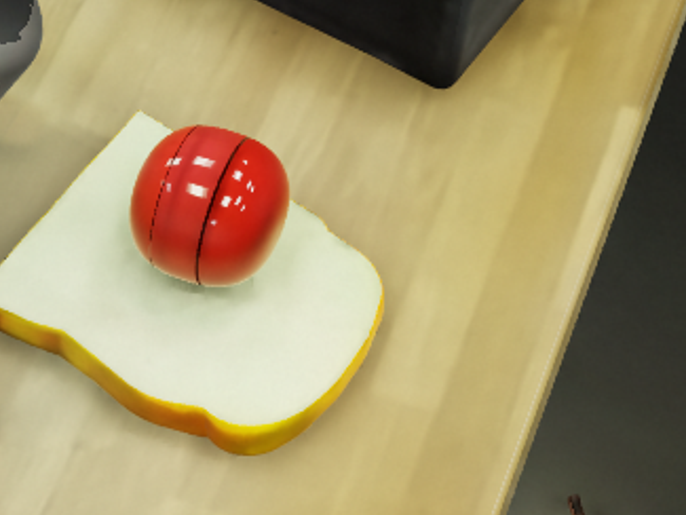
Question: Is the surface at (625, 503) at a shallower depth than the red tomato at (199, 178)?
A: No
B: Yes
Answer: A

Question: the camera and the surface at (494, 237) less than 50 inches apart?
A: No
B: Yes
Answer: B

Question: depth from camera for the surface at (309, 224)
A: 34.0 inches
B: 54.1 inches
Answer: A

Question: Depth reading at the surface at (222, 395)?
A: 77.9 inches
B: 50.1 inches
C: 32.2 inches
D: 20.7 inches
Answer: C

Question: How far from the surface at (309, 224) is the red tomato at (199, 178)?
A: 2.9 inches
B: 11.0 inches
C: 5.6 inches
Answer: A

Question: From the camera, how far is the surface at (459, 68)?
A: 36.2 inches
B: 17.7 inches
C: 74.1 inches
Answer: A

